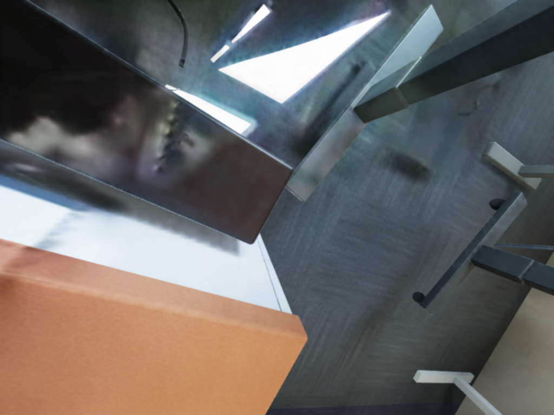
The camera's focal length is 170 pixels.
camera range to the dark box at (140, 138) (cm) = 23.7
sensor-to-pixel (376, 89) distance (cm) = 40.9
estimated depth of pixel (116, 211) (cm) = 27.9
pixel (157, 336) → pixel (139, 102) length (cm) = 27.6
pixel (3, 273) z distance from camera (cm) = 12.1
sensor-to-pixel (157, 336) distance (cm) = 15.6
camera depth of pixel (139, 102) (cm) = 22.8
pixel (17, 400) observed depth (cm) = 14.0
